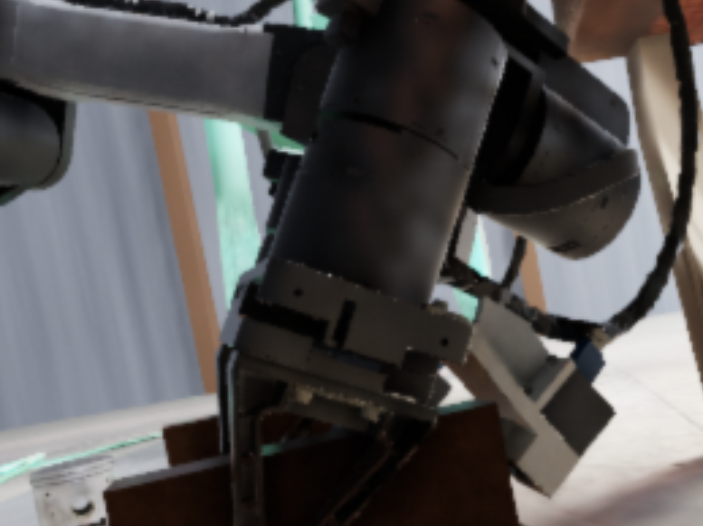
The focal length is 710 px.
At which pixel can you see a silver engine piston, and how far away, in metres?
[93, 478], 0.562 metres

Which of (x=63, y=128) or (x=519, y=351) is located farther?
(x=63, y=128)

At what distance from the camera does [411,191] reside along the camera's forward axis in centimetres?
23.8

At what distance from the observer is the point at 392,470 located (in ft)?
0.726

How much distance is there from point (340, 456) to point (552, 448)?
3.15 inches

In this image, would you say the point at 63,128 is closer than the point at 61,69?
No

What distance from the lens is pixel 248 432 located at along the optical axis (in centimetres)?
22.6

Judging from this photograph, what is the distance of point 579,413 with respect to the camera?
0.260 meters

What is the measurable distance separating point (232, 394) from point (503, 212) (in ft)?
0.397

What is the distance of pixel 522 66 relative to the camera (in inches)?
10.60

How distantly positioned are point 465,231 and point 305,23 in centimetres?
125.1

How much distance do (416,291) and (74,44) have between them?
357 millimetres

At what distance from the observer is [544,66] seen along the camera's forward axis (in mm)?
282

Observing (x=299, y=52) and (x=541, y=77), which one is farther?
(x=299, y=52)

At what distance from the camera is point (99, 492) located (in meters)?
0.562

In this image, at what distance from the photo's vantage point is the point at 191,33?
1.611 feet

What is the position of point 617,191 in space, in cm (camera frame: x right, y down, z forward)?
(10.8, -3.1, 27.9)

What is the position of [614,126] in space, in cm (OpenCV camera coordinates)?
(11.4, -6.1, 30.0)
